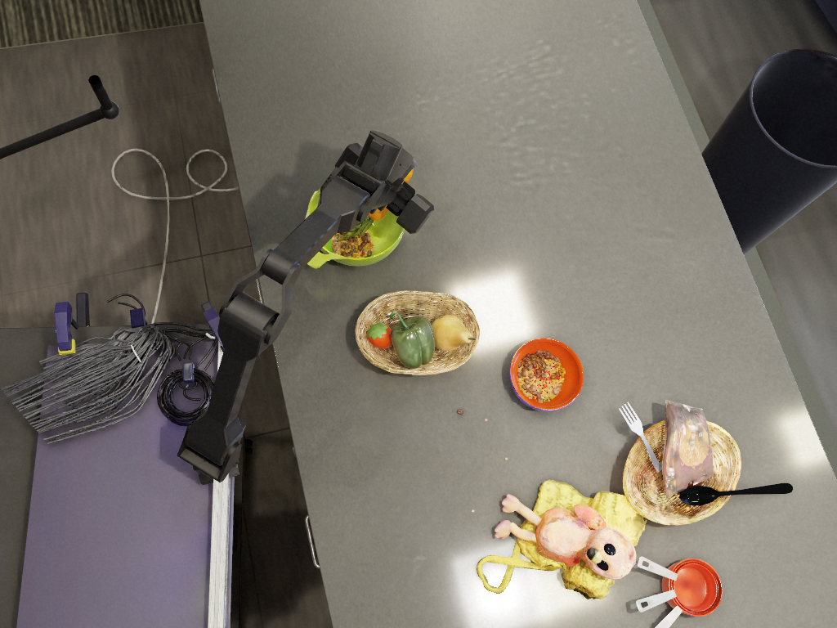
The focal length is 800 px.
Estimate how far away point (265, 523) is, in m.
2.262
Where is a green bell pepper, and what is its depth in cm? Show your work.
Location: (420, 346)
Edge pixels: (411, 317), (414, 368)
Size in pixels = √((414 − 411)² + (368 − 317)²) = 51 px
Actual size ≈ 9.6 cm
Depth = focal length × actual size / size in pixels = 800 × 9.6 / 51 = 150.6 cm
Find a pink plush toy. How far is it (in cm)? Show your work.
Location: (556, 545)
Edge pixels: (560, 561), (577, 504)
Size in pixels = √((577 − 560)² + (561 − 504)²) = 59 px
Actual size ≈ 9.8 cm
Depth = focal length × actual size / size in pixels = 800 × 9.8 / 59 = 132.9 cm
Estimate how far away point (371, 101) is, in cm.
169.4
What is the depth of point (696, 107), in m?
2.856
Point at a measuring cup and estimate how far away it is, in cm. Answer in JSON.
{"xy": [689, 584], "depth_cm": 138.2}
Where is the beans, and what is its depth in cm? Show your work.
Location: (543, 356)
Edge pixels: (531, 398), (549, 350)
Size in pixels = √((549 − 531)² + (398 − 350)²) = 51 px
Actual size ≈ 9.8 cm
Depth = focal length × actual size / size in pixels = 800 × 9.8 / 51 = 153.7 cm
